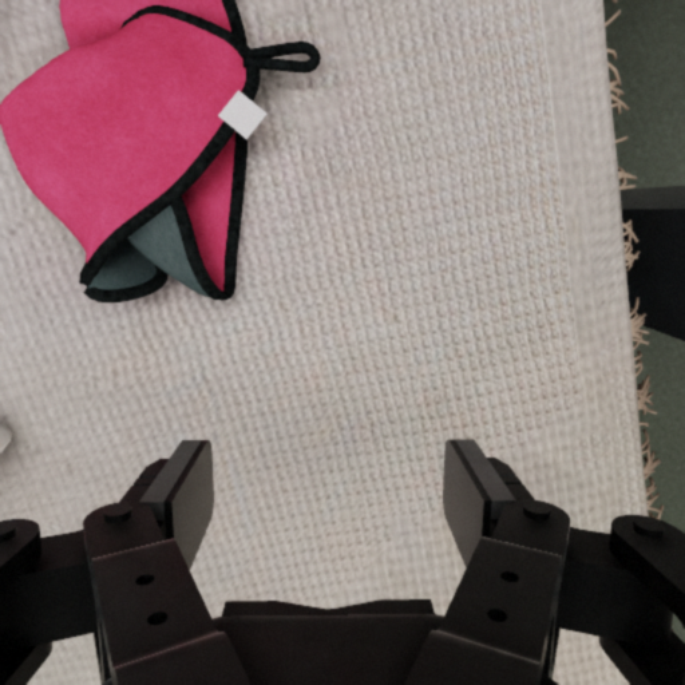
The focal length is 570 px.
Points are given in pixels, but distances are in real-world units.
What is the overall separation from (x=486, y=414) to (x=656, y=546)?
0.324 meters

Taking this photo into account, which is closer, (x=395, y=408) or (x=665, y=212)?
(x=395, y=408)

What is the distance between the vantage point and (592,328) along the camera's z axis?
40.4 centimetres

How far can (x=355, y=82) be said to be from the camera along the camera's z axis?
0.364 metres

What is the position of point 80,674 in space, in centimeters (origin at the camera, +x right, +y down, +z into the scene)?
(-21.0, 26.7, 45.9)

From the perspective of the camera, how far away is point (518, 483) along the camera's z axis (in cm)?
13.3

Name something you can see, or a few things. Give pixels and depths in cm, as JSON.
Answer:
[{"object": "pink cloth", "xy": [123, 158], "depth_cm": 33.0}]

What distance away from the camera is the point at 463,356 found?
0.407 m

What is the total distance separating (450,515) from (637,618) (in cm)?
5.2

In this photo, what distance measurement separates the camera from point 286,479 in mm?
425

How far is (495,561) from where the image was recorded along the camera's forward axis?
84 mm

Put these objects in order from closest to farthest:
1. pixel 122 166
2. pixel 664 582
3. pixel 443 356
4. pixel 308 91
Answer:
pixel 664 582
pixel 122 166
pixel 308 91
pixel 443 356

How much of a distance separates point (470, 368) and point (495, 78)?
0.633 ft

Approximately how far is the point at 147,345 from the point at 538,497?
1.013 ft

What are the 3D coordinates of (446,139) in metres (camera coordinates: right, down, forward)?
(0.068, -0.132, 0.373)

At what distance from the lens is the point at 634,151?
107.0cm

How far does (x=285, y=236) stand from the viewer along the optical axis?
15.18 inches

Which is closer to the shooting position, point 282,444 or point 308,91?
point 308,91
